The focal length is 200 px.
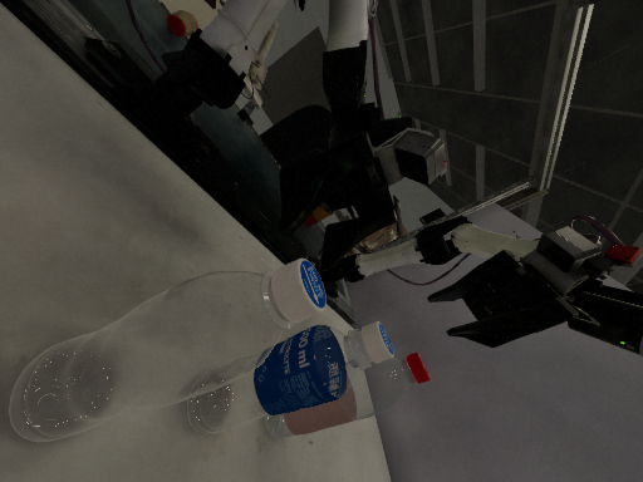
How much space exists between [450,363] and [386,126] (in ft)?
2.425

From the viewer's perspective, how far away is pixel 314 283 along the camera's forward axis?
10.5cm

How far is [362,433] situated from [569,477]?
436mm

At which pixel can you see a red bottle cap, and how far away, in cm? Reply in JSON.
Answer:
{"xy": [418, 367], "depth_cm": 24.1}

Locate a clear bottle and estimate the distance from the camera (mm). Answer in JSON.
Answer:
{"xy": [211, 308], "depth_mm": 92}

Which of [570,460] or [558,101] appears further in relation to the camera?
[558,101]

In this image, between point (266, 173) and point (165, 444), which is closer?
point (165, 444)

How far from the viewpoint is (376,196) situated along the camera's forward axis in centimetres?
25.5

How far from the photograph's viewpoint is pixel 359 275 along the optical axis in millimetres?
657

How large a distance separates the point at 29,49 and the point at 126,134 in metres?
0.106

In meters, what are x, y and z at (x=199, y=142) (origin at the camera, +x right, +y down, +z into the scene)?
(-0.253, -0.204, 0.415)

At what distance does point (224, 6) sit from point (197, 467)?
58.6cm

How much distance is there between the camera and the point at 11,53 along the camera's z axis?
0.716 feet

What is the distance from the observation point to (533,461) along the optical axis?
1.522ft

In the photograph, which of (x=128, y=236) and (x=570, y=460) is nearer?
(x=128, y=236)

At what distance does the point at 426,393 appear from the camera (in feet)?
2.060

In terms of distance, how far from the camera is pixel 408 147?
0.200m

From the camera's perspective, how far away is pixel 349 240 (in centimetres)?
27.2

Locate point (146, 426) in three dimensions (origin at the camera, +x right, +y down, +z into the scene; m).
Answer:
(-0.157, 0.166, 0.180)
